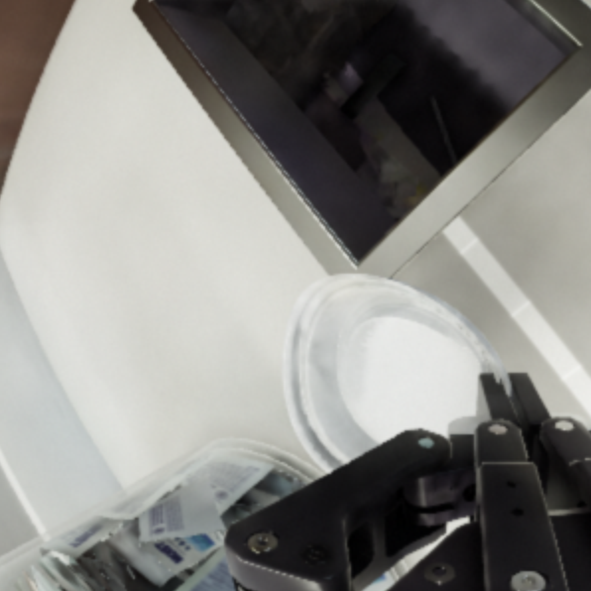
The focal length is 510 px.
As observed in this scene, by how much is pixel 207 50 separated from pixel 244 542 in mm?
326

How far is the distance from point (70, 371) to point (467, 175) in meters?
0.434

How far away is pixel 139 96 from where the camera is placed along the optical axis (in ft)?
1.133

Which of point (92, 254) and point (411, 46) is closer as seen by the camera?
point (92, 254)

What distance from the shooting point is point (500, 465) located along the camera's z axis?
9.2 centimetres

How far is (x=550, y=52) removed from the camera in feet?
1.576

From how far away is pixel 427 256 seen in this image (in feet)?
0.784

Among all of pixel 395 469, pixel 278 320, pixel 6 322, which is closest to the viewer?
pixel 395 469

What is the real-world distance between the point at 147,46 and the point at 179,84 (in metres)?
0.051

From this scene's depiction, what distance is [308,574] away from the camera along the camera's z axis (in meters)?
0.074

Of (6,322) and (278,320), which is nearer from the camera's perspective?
(278,320)

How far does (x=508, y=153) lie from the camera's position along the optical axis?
0.668 ft

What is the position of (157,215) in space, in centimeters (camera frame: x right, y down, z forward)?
(-9.9, -5.5, 35.3)

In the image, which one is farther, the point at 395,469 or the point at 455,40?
the point at 455,40

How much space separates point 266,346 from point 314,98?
1.564ft

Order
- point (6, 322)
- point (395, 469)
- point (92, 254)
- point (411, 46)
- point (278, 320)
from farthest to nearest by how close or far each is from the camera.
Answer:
point (411, 46) → point (6, 322) → point (92, 254) → point (278, 320) → point (395, 469)

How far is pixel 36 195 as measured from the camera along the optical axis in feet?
1.541

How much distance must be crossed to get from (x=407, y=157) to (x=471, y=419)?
53.6 cm

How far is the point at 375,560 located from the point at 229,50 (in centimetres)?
35.1

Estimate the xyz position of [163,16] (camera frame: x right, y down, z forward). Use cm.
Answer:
(-10.1, -19.2, 31.8)

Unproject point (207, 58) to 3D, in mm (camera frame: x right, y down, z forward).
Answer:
(-65, -157, 317)

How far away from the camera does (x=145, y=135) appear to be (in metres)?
0.347

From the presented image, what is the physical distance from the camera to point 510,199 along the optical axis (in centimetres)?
20.9
